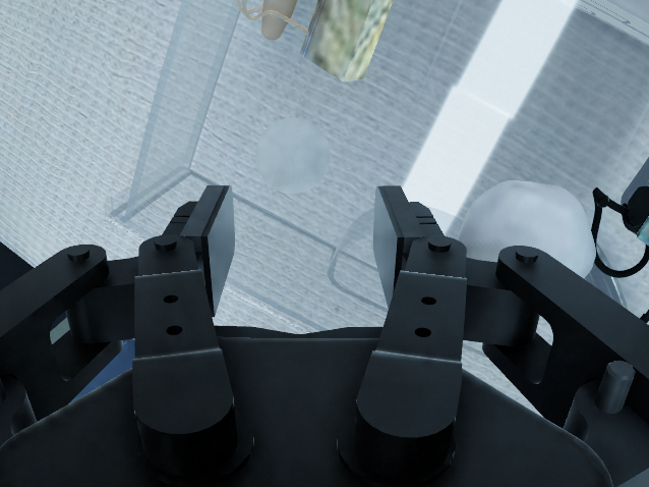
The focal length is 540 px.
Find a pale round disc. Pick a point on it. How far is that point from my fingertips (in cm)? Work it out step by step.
Where the fingertips would meet: pixel (304, 223), depth ≈ 15.4 cm
Pale round disc: pixel (304, 163), depth ≈ 16.8 cm
Forward = object depth - fingertip depth = 16.8 - 15.4 = 1.4 cm
Right of the fingertips ≈ 0.0 cm
Down from the fingertips ≈ -1.7 cm
Distance = √(forward² + right² + down²) = √(1.4² + 0.0² + (-1.7)²) = 2.2 cm
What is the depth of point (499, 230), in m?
0.143
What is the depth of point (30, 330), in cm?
8.6
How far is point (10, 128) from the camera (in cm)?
40.8
